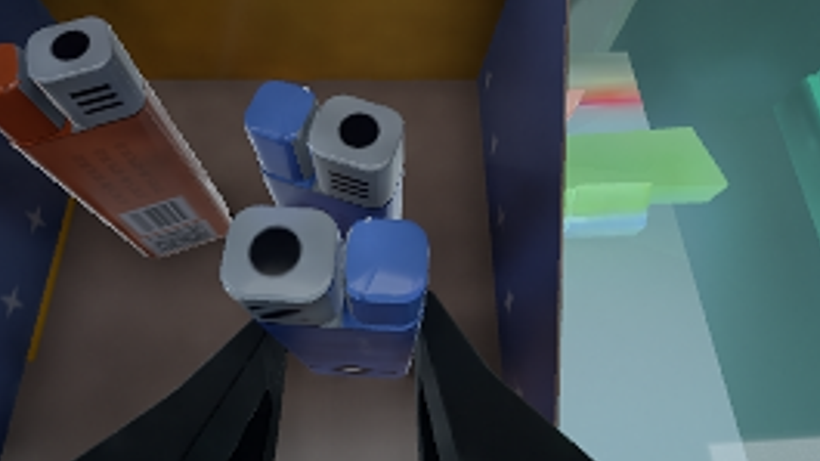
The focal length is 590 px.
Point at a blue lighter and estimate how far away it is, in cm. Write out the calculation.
Location: (357, 276)
Endpoints: (222, 279), (423, 304)
Size in pixels = √((423 − 222)² + (304 − 279)²) = 203 px
True size ≈ 2.4 cm
Distance from the camera = focal length × true size / size in pixels = 590 × 2.4 / 203 = 7.0 cm
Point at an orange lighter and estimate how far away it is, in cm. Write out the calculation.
Location: (100, 146)
Endpoints: (49, 175), (160, 103)
Size in pixels = √((160 − 49)² + (175 − 103)²) = 132 px
True size ≈ 2.5 cm
Distance from the camera = focal length × true size / size in pixels = 590 × 2.5 / 132 = 11.2 cm
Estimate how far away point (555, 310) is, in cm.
11.5
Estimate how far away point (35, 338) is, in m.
0.15
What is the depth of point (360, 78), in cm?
19.3
